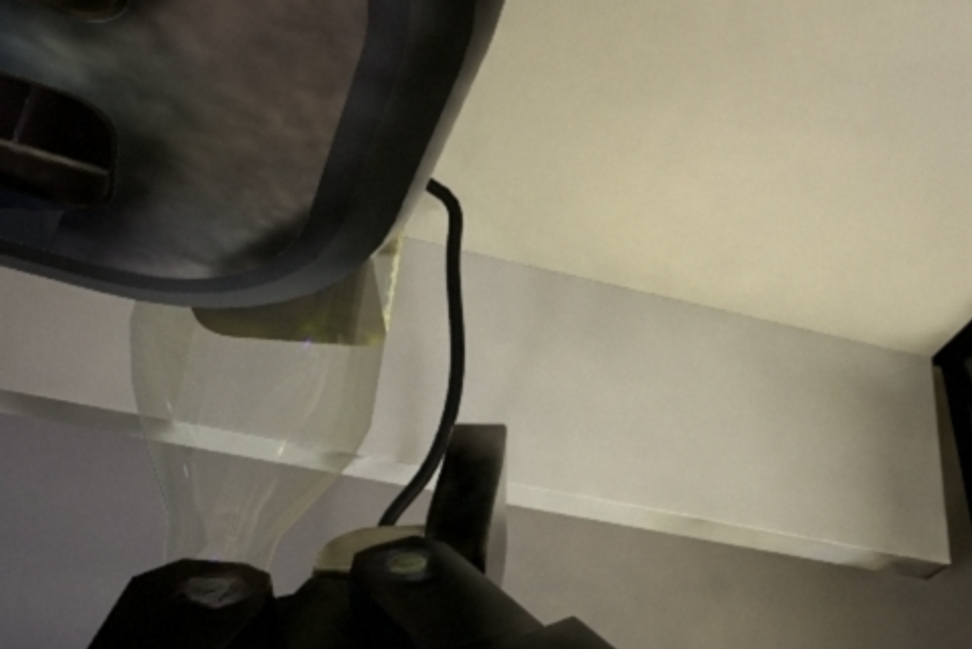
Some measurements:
**Could you tell me how far to the left or right pixel [568, 589] is from the fingers? Measure in m.**
Left by 0.042 m

**How far do you have to raise or lower the gripper, in its own frame, to point straight at pixel [568, 589]? Measure in m.**
Down by 0.188 m

**Report the distance pixel [568, 589] lies ahead of the fingertips along the gripper's heading. Measure in m.**
About 0.264 m

